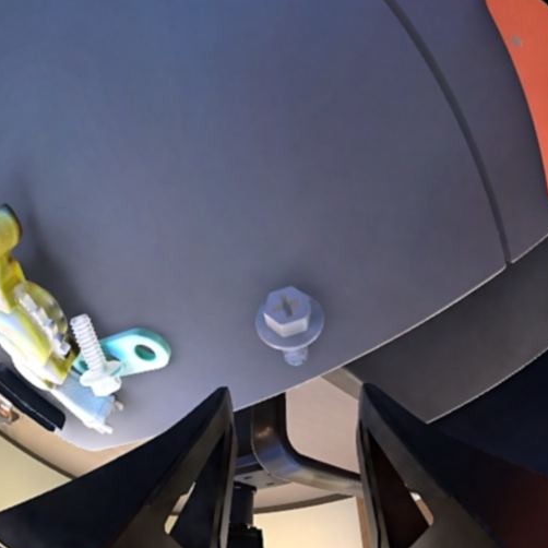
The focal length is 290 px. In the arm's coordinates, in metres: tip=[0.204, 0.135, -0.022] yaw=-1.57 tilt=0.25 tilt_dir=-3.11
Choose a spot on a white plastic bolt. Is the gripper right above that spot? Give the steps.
White plastic bolt: pixel (106, 372)
Going straight down, the gripper lands at: (290, 323)
Gap right in the picture ≈ -0.121 m
Gap up in the picture ≈ -0.053 m
Picture right, in the arm's axes = (cos(yaw), sin(yaw)) = (cos(-1.57), sin(-1.57)) = (0.001, -1.000)
Picture up, in the arm's axes = (-sin(yaw), cos(yaw)) = (1.000, 0.001)
Move = gap right × picture right + gap up × picture up = -0.121 × (0.001, -1.000) + (-0.053) × (1.000, 0.001) = (-0.053, 0.121) m
Target = tip + move = (0.204, 0.135) + (-0.053, 0.121) = (0.151, 0.256) m
Distance to move = √((-0.053)² + 0.121²) = 0.132 m
Lined up (within 0.02 m)? 0.132 ≥ 0.02, so no
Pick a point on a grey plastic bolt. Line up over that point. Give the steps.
Grey plastic bolt: pixel (280, 326)
Going straight down, the gripper lands at: (290, 323)
Gap right in the picture ≈ -0.005 m
Gap up in the picture ≈ -0.002 m
Picture right, in the arm's axes = (cos(yaw), sin(yaw)) = (cos(-1.57), sin(-1.57)) = (0.001, -1.000)
Picture up, in the arm's axes = (-sin(yaw), cos(yaw)) = (1.000, 0.001)
Move = gap right × picture right + gap up × picture up = -0.005 × (0.001, -1.000) + (-0.002) × (1.000, 0.001) = (-0.002, 0.005) m
Target = tip + move = (0.204, 0.135) + (-0.002, 0.005) = (0.202, 0.140) m
Distance to move = √((-0.002)² + 0.005²) = 0.005 m
Lined up before the move (within 0.02 m)? 0.005 < 0.02, so yes
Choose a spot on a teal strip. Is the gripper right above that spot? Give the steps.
Teal strip: pixel (150, 338)
Going straight down, the gripper lands at: (290, 323)
Gap right in the picture ≈ -0.086 m
Gap up in the picture ≈ -0.035 m
Picture right, in the arm's axes = (cos(yaw), sin(yaw)) = (cos(-1.57), sin(-1.57)) = (0.001, -1.000)
Picture up, in the arm's axes = (-sin(yaw), cos(yaw)) = (1.000, 0.001)
Move = gap right × picture right + gap up × picture up = -0.086 × (0.001, -1.000) + (-0.035) × (1.000, 0.001) = (-0.035, 0.086) m
Target = tip + move = (0.204, 0.135) + (-0.035, 0.086) = (0.169, 0.221) m
Distance to move = √((-0.035)² + 0.086²) = 0.093 m
Lined up (within 0.02 m)? 0.093 ≥ 0.02, so no
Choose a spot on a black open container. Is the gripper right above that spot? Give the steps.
Black open container: pixel (43, 411)
Going straight down, the gripper lands at: (290, 323)
Gap right in the picture ≈ -0.281 m
Gap up in the picture ≈ -0.165 m
Picture right, in the arm's axes = (cos(yaw), sin(yaw)) = (cos(-1.57), sin(-1.57)) = (0.001, -1.000)
Picture up, in the arm's axes = (-sin(yaw), cos(yaw)) = (1.000, 0.001)
Move = gap right × picture right + gap up × picture up = -0.281 × (0.001, -1.000) + (-0.165) × (1.000, 0.001) = (-0.165, 0.281) m
Target = tip + move = (0.204, 0.135) + (-0.165, 0.281) = (0.039, 0.416) m
Distance to move = √((-0.165)² + 0.281²) = 0.326 m
Lined up (within 0.02 m)? 0.326 ≥ 0.02, so no
